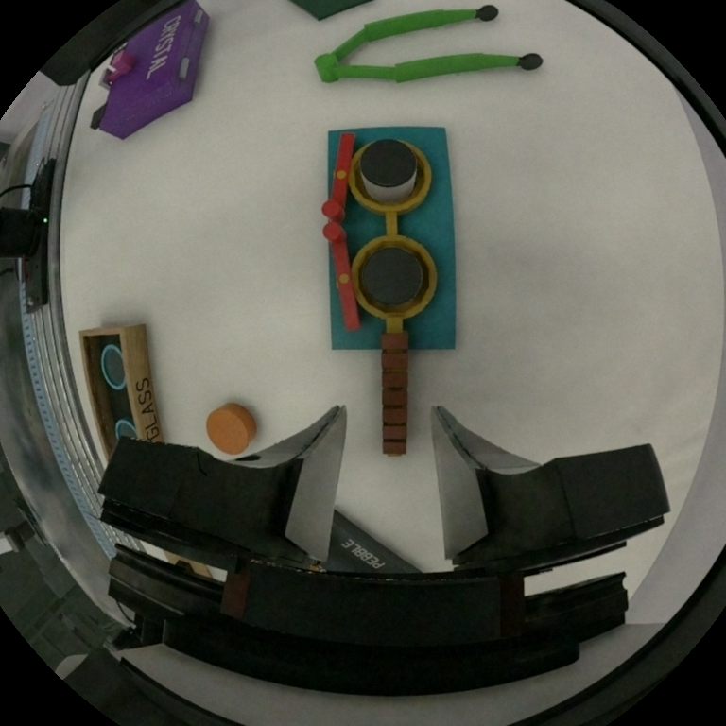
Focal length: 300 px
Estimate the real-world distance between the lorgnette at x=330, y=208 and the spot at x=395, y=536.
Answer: I get 23.9 cm.
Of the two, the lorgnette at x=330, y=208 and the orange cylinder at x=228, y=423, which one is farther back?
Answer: The orange cylinder is the more distant one.
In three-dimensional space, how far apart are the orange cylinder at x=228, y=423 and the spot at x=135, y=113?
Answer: roughly 27.8 cm
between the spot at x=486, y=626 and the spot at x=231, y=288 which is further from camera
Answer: The spot at x=231, y=288 is further.
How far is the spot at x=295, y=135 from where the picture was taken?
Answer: About 16.0 cm from the camera.
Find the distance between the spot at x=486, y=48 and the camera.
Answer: Estimated at 12.6 cm.
